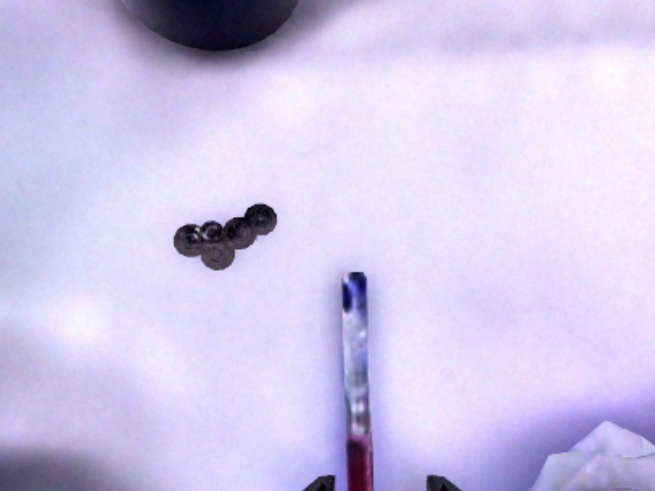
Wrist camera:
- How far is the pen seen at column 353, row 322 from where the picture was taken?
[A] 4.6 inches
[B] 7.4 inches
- [A] 4.6 inches
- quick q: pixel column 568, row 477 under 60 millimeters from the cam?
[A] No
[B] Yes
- [A] No
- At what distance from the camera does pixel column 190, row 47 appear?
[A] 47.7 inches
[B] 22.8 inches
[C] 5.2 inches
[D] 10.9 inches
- [C] 5.2 inches
